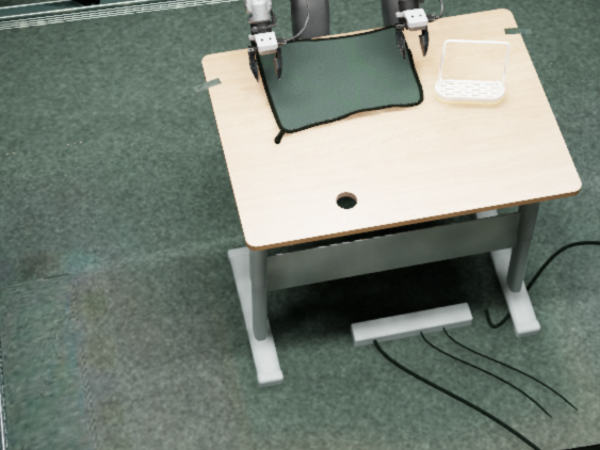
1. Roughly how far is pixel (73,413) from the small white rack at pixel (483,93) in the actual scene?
1.31 metres
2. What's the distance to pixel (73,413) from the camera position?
4.14 metres
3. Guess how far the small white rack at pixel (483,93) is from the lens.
3.93 metres
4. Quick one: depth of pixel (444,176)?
3.78 metres
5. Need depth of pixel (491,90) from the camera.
3.92 metres
